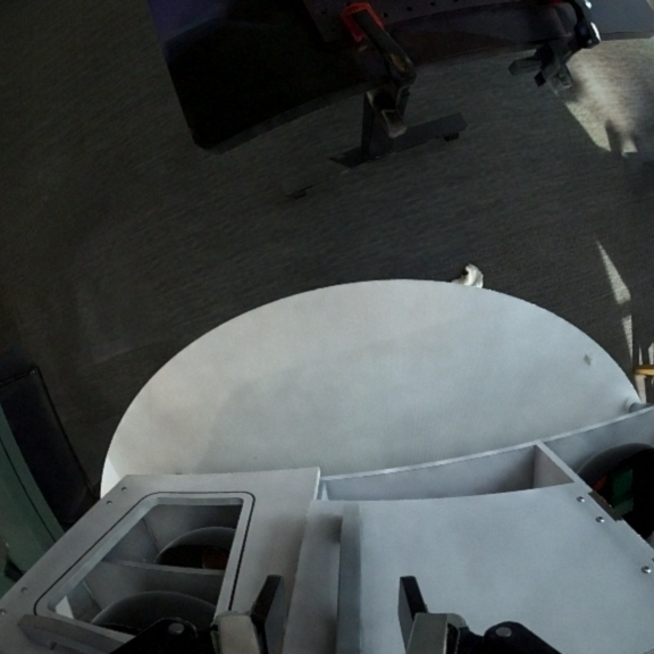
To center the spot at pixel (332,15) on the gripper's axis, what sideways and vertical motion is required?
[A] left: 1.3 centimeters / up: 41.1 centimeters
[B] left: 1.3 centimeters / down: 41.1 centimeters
A
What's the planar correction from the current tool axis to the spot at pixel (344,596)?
right: 0.1 centimeters / down: 1.5 centimeters
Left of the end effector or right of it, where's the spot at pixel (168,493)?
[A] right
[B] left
B
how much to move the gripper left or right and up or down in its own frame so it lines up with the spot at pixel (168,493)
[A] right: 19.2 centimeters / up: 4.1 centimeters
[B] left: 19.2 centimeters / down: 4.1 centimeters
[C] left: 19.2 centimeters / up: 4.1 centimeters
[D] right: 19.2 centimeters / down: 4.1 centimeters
B
